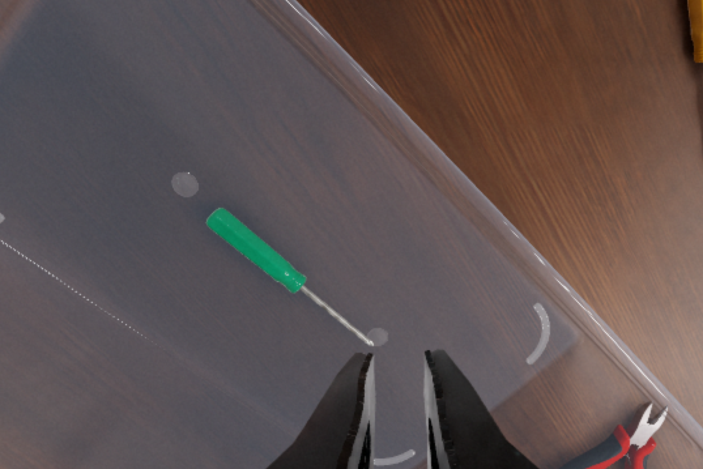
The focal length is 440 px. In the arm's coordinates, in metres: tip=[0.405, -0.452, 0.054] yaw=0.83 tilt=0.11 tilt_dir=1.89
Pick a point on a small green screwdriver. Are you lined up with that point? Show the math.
Small green screwdriver: pixel (284, 274)
Going straight down, the gripper lands at: (386, 209)
Error right in the image ≈ -0.049 m
Error up in the image ≈ -0.028 m
Image right, in the arm's axes = (cos(yaw), sin(yaw)) = (cos(0.83), sin(0.83)) = (0.675, 0.738)
Image up, in the arm's axes = (-sin(yaw), cos(yaw)) = (-0.738, 0.675)
Move = error right · image right + error up · image up = -0.049 · (0.675, 0.738) + (-0.028) · (-0.738, 0.675) = (-0.012, -0.055) m
New position = tip + move = (0.405, -0.452) + (-0.012, -0.055) = (0.393, -0.507) m
Length of the move = √((-0.012)² + (-0.055)²) = 0.056 m
Lined up (within 0.02 m)? 0.056 ≥ 0.02, so no
